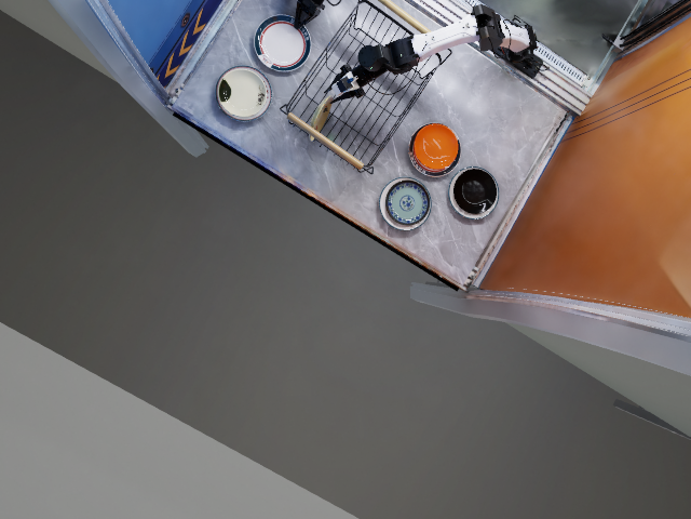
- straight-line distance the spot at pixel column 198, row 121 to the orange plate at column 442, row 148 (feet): 3
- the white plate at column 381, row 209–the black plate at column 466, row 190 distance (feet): 1
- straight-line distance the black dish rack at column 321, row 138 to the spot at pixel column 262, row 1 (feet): 2
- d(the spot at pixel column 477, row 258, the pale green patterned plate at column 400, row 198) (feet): 1
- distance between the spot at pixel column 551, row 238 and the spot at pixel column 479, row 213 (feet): 1
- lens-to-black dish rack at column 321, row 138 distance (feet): 5
